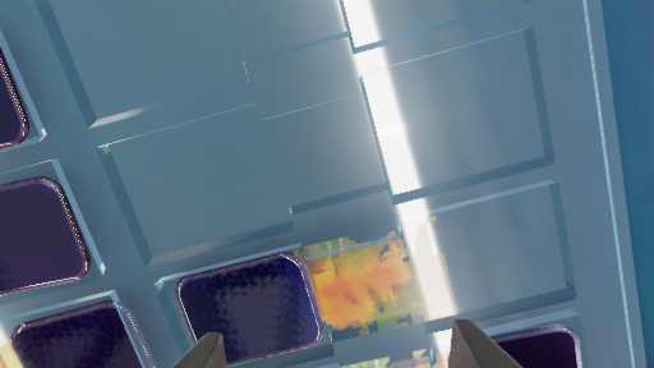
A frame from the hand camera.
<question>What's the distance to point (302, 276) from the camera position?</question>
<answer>Roughly 17.5 cm from the viewpoint.</answer>
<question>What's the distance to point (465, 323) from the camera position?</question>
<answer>Roughly 10.3 cm from the viewpoint.</answer>
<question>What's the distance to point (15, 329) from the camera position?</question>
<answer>Roughly 18.2 cm from the viewpoint.</answer>
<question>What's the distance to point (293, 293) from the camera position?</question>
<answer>Roughly 17.7 cm from the viewpoint.</answer>
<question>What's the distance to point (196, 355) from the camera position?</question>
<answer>Roughly 9.8 cm from the viewpoint.</answer>
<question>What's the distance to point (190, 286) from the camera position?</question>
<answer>Roughly 17.6 cm from the viewpoint.</answer>
